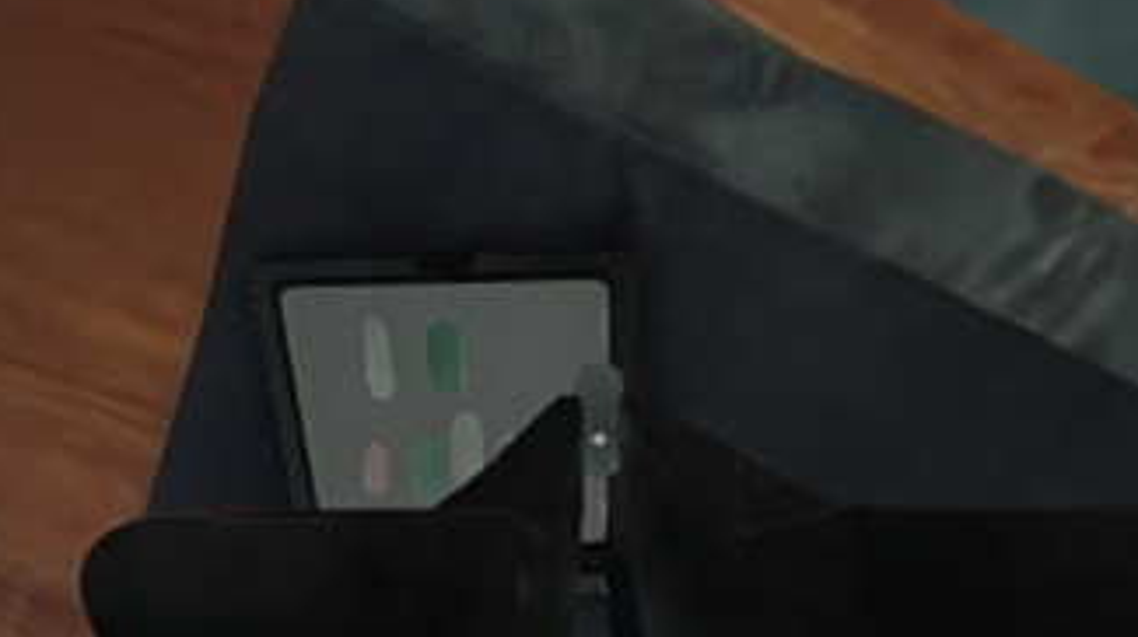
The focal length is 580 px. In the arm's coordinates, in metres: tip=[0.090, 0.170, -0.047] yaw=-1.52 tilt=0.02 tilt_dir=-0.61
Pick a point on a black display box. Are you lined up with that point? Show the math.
Black display box: at (547, 316)
Going straight down, the gripper lands at: (584, 356)
Offset right in the image ≈ -0.008 m
Offset up in the image ≈ 0.010 m
Image right, in the arm's axes = (cos(yaw), sin(yaw)) = (cos(-1.52), sin(-1.52)) = (0.051, -0.999)
Image up, in the arm's axes = (-sin(yaw), cos(yaw)) = (0.999, 0.051)
Move = offset right · image right + offset up · image up = -0.008 · (0.051, -0.999) + 0.010 · (0.999, 0.051) = (0.010, 0.009) m
New position = tip + move = (0.090, 0.170) + (0.010, 0.009) = (0.100, 0.179) m
Length of the move = √(0.010² + 0.009²) = 0.013 m
Lined up (within 0.02 m)? 0.013 < 0.02, so yes
